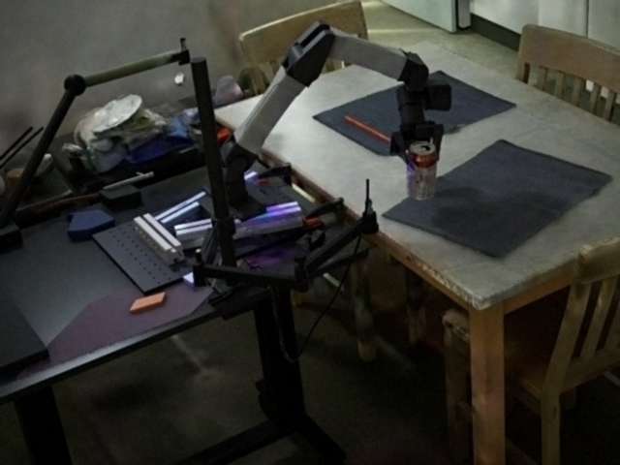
Of the purple sheet near (94, 330) and the chair near (599, 69), which has the smaller depth?
Answer:
purple sheet
depth from camera for the placemat near (503, 194)
Measure in metres.
Answer:
2.65
How far is the point at (506, 447) from where the picture was taken (metres)?
Answer:
2.74
What distance separates the point at (285, 141) from the camera (metres)?
Answer:
3.00
The point at (108, 452) is how far from the camera (metres)?
Answer:
3.16
How far does the point at (541, 370) lie from the point of view of this shot (metres)?
Answer:
2.57
